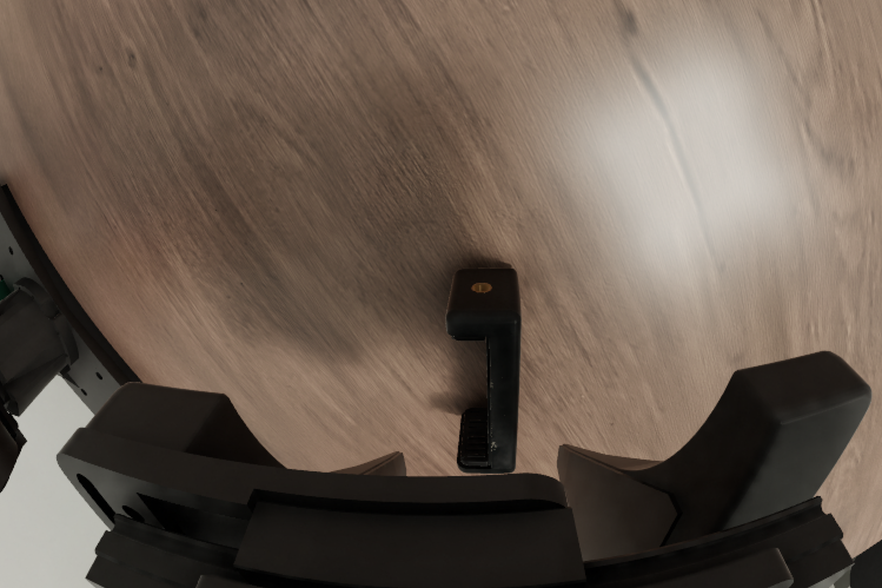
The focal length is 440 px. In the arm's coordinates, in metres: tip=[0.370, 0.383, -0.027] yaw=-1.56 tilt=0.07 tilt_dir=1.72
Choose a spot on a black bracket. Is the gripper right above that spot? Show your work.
Black bracket: at (486, 305)
Where the gripper would land: (485, 374)
Error right in the image ~ 0.003 m
Error up in the image ~ 0.055 m
Image right, in the arm's axes = (cos(yaw), sin(yaw)) = (cos(-1.56), sin(-1.56)) = (0.011, -1.000)
Image up, in the arm's axes = (-sin(yaw), cos(yaw)) = (1.000, 0.011)
Move = error right * image right + error up * image up = 0.003 * (0.011, -1.000) + 0.055 * (1.000, 0.011) = (0.055, -0.002) m
Goal = tip + move = (0.370, 0.383) + (0.055, -0.002) = (0.425, 0.381) m
Distance to move = sqrt(0.055**2 + (-0.002)**2) = 0.055 m
Lined up (within 0.02 m)? 0.055 >= 0.02, so no
